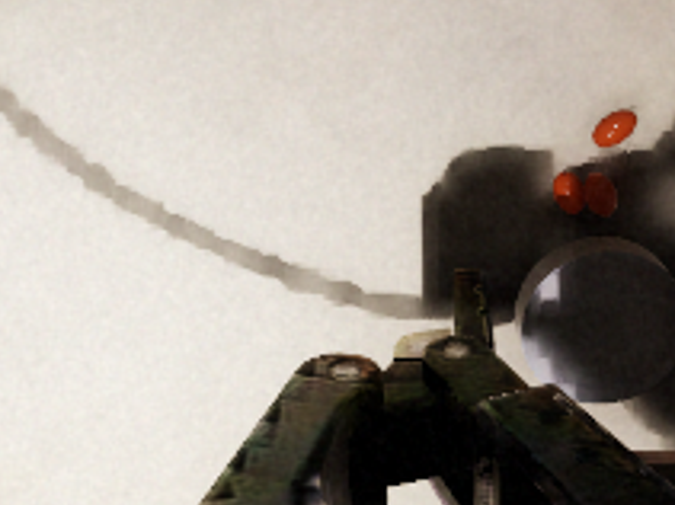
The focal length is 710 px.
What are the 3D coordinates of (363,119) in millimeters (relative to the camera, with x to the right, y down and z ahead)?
(7, -30, 160)

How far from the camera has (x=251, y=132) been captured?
16.4 cm

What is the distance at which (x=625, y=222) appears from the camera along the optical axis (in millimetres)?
158

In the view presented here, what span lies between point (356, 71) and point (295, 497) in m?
0.099

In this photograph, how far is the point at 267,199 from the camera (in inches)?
6.65

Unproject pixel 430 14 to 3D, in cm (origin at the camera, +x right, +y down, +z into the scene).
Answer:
(2.1, -5.1, 15.0)

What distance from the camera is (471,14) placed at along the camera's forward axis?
14.9cm

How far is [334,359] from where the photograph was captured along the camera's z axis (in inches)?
4.68

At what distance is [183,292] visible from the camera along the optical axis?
0.589ft

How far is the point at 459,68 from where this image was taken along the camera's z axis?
0.153 meters

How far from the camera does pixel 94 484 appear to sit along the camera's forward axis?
0.662 ft

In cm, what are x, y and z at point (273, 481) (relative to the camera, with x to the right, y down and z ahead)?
(-0.7, 2.9, 9.0)

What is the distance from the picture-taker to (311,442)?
3.82 inches
